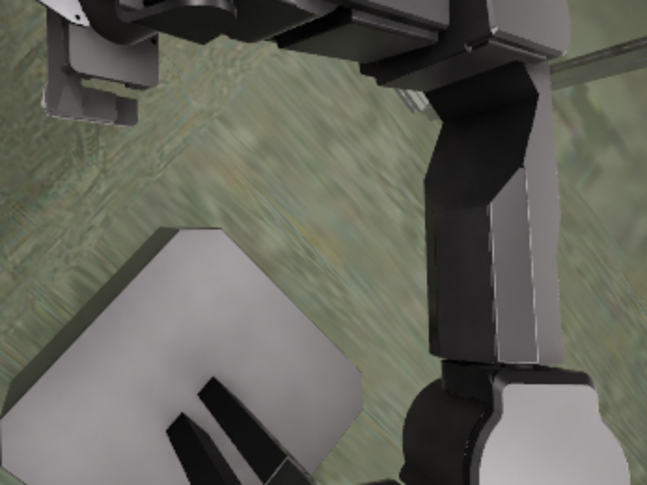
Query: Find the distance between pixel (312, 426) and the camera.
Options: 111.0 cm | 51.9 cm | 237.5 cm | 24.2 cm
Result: 111.0 cm
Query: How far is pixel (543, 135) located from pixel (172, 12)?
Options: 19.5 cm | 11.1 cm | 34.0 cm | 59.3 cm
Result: 34.0 cm
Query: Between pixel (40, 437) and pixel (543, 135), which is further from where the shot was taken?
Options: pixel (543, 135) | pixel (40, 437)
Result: pixel (40, 437)
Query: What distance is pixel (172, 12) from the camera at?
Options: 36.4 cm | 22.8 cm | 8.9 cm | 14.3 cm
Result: 22.8 cm
